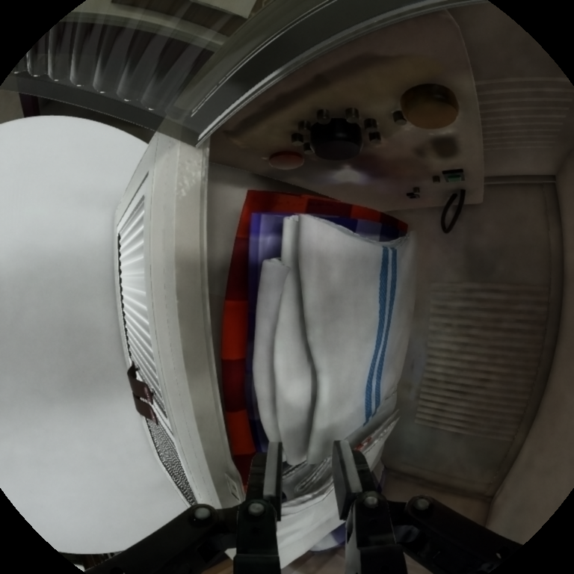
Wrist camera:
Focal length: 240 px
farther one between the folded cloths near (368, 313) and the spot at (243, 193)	spot at (243, 193)
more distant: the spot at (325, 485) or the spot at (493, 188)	spot at (493, 188)
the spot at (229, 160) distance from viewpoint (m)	0.137
